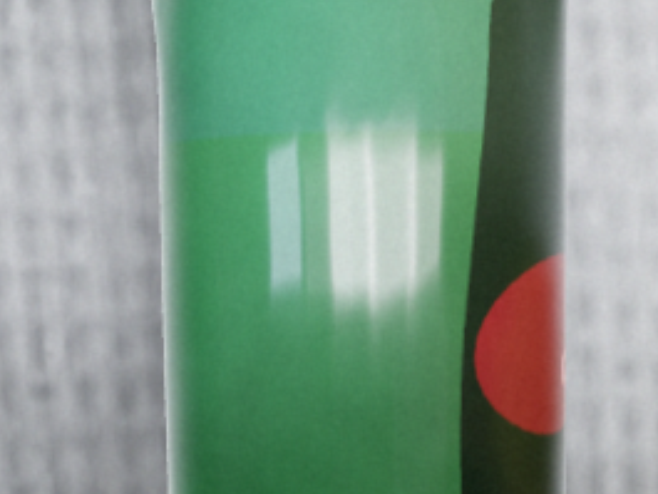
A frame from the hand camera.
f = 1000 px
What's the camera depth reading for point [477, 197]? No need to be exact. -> The camera sees point [477, 197] at a depth of 6 inches.
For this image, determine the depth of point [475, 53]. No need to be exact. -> The camera depth at point [475, 53] is 6 inches.
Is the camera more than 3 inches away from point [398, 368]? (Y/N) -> Y.
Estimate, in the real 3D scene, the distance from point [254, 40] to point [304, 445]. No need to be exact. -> The estimated distance from point [304, 445] to point [254, 40] is 2 inches.
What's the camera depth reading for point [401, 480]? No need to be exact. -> By my estimate, point [401, 480] is 5 inches from the camera.
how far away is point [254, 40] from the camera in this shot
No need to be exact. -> The camera depth at point [254, 40] is 6 inches.
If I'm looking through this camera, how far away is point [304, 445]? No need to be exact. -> Point [304, 445] sits 6 inches from the camera.
